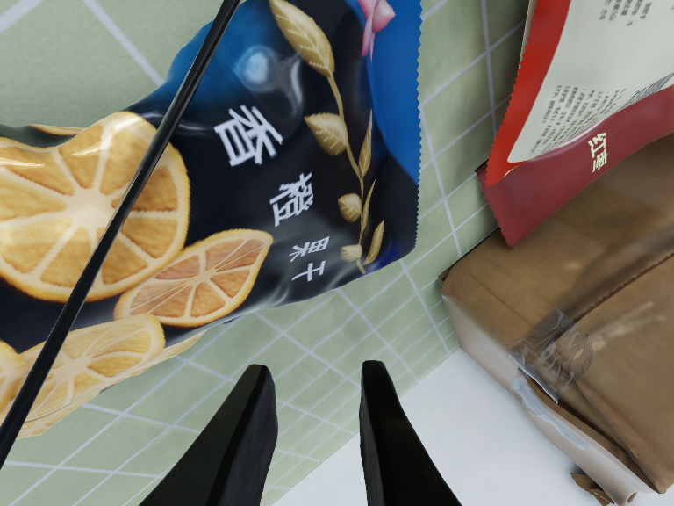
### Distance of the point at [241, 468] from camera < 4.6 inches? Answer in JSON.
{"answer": true}

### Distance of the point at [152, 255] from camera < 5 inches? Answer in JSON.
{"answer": true}

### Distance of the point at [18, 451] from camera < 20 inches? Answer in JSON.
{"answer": true}

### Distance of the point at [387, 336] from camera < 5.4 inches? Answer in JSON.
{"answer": false}

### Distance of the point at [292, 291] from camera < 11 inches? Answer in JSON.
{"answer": true}

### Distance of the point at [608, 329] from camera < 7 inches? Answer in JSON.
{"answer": false}

